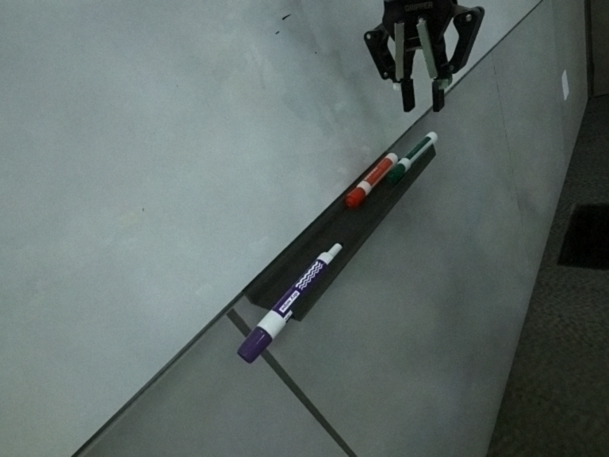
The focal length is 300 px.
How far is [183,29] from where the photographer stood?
0.271 m

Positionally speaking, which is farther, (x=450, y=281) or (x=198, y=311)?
(x=450, y=281)

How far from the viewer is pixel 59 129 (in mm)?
225

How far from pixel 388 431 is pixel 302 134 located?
0.484 meters

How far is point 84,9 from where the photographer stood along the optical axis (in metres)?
0.231

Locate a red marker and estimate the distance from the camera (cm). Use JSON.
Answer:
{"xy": [383, 171], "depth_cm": 41.2}

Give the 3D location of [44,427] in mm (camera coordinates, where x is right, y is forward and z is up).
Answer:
(-172, 227, -134)

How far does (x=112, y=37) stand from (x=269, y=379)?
1.104 ft

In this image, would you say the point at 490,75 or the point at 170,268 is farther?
the point at 490,75

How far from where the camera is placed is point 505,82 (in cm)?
83.2

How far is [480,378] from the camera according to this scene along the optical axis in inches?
29.38

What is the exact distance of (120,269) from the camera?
25.0 centimetres

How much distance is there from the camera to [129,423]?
0.258 metres

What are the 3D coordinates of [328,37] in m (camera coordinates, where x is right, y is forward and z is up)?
(0.034, 0.376, 0.238)

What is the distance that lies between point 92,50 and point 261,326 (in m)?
0.235

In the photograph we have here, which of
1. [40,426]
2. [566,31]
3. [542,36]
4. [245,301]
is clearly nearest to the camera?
[40,426]

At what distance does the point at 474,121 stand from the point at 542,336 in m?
0.799

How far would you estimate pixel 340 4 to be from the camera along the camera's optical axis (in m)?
0.388

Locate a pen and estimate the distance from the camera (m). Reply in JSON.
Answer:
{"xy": [419, 151], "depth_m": 0.403}
